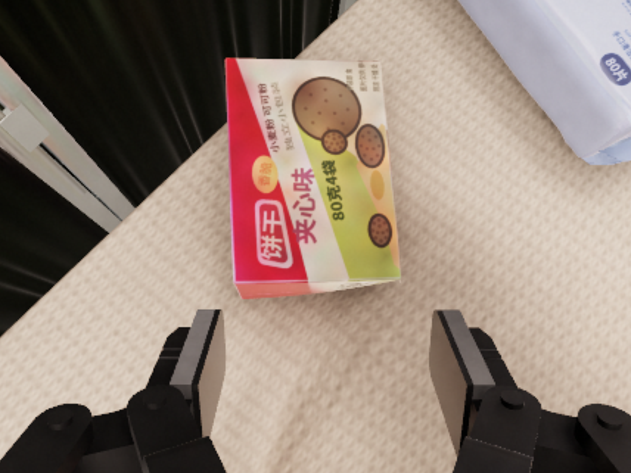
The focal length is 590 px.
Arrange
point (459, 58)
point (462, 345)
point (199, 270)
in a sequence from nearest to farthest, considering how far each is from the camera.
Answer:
point (462, 345)
point (199, 270)
point (459, 58)

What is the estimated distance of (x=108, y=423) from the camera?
0.128 m

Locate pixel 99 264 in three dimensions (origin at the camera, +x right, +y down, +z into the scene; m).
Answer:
(-0.143, 0.019, 0.390)

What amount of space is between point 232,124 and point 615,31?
0.819 ft

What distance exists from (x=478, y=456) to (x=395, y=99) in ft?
1.160

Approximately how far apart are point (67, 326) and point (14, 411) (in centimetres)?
5.9

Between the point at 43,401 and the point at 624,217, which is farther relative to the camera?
the point at 624,217

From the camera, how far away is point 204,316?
16.2 centimetres

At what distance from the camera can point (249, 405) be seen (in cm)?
36.8

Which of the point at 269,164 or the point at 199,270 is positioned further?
the point at 199,270

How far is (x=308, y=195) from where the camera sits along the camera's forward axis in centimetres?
35.8

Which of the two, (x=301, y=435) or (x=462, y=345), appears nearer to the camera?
(x=462, y=345)

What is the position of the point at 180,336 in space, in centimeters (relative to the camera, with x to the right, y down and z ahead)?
(-3.7, 2.7, 16.0)

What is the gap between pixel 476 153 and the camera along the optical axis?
16.64 inches

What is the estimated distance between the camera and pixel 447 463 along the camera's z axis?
0.371m

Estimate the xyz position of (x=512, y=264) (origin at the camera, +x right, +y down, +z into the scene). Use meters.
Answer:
(0.134, 0.019, 0.404)

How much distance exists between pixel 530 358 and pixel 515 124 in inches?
6.57

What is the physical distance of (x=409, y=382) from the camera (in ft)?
1.251

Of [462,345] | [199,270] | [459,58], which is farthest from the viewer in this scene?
[459,58]

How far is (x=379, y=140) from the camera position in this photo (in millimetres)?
371

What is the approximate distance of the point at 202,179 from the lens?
40.8 centimetres

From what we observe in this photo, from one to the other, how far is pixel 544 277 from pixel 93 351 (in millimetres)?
302

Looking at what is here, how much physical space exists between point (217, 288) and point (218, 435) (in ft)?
0.302
